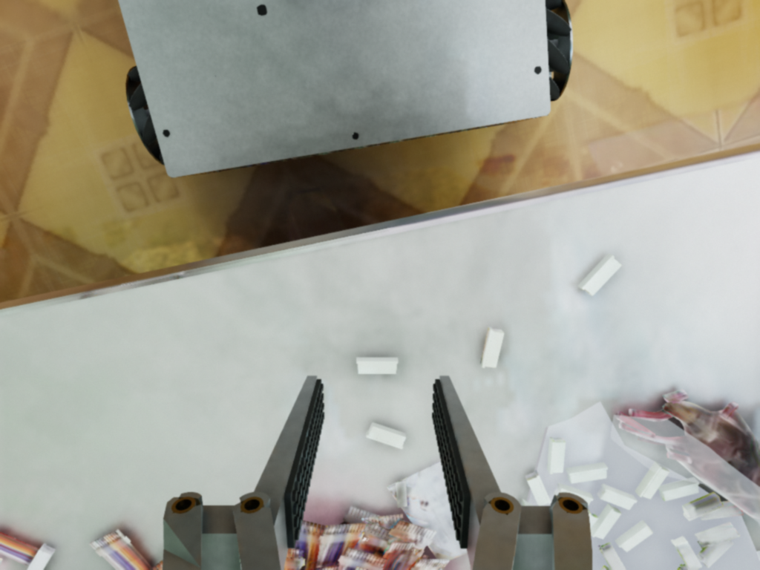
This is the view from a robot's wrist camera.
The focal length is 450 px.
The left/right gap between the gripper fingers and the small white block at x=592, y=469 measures thirteen centimetres right.
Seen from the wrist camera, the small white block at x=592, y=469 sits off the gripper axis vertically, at seven centimetres down.
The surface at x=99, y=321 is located sixteen centimetres from the end effector's fingertips.
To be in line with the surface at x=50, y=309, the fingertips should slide seventeen centimetres left.
